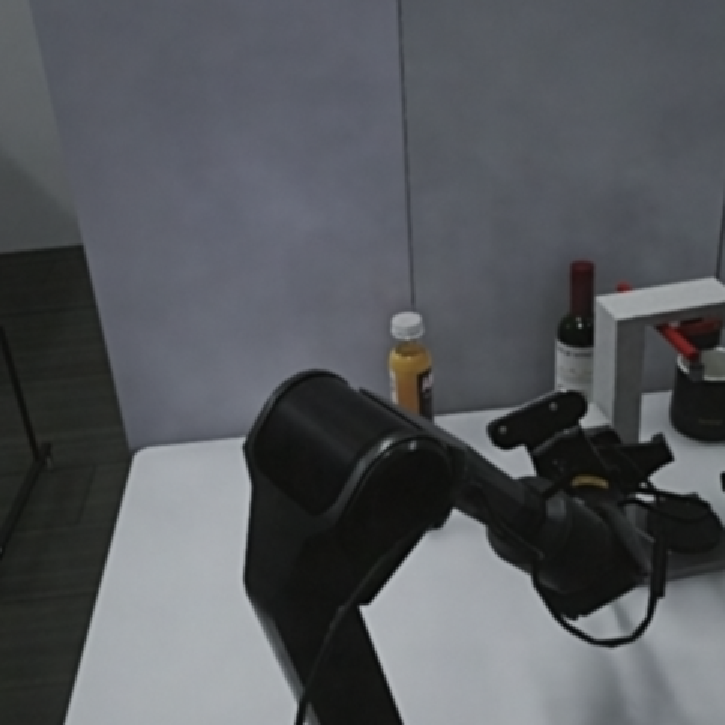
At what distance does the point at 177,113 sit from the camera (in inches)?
42.04

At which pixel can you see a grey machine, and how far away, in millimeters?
(707,317), 886 millimeters

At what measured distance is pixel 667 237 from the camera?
1193 millimetres

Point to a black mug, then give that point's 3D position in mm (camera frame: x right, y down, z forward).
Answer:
[704, 416], at (430, 67, 1181)

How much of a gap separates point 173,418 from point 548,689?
2.033 feet

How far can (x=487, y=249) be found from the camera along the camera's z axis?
1.185m

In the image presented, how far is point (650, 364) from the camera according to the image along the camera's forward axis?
1.288 m

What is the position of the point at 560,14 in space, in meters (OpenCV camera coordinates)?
(0.227, -0.399, 1.040)

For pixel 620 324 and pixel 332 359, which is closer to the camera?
pixel 620 324

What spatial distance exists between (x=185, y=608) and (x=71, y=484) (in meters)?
1.592

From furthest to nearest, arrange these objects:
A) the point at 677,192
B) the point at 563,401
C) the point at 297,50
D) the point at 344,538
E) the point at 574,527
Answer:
the point at 677,192
the point at 297,50
the point at 563,401
the point at 574,527
the point at 344,538

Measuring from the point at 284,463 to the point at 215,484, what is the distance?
76.1 cm

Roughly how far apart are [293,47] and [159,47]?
0.495 ft

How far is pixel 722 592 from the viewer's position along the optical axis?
3.242 feet

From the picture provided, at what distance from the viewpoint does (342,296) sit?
1.202 meters

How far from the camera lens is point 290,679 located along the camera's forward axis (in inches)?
20.37

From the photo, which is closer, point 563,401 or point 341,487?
point 341,487

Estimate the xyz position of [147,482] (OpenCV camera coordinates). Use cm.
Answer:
(-28.1, 15.6, 123.4)

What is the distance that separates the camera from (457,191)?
3.744ft
